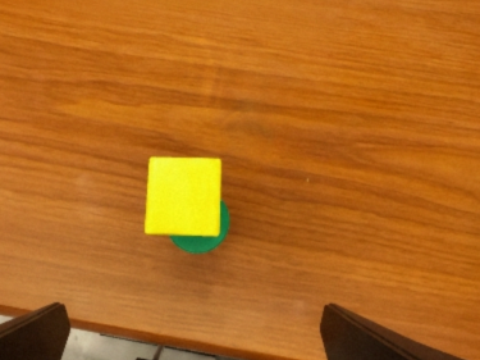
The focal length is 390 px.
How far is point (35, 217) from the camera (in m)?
0.237
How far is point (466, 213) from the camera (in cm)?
23.8
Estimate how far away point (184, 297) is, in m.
0.227
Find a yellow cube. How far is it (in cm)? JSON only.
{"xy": [168, 206], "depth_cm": 15.0}
